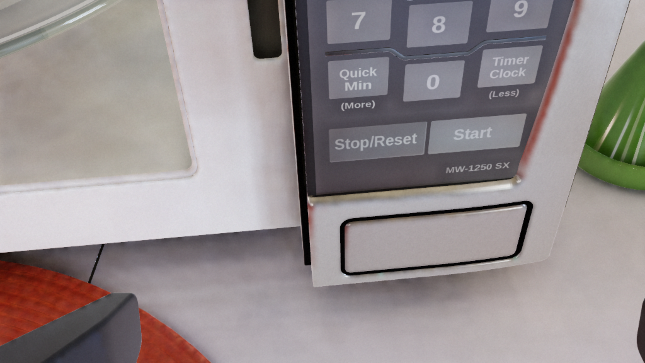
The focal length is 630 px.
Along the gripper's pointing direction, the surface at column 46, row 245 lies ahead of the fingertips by 4.9 inches.
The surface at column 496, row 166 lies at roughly 7.7 inches from the camera.
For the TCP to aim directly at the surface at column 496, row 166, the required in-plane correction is 1.7 inches right and 0.0 inches up.
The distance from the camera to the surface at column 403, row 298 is 10.0 inches.
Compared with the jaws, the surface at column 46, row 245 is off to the left.
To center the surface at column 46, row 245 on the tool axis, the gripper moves 4.7 inches left and 1.6 inches down.
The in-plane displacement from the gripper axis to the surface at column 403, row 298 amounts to 0.8 inches right and 2.6 inches down.
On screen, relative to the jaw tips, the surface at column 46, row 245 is higher.
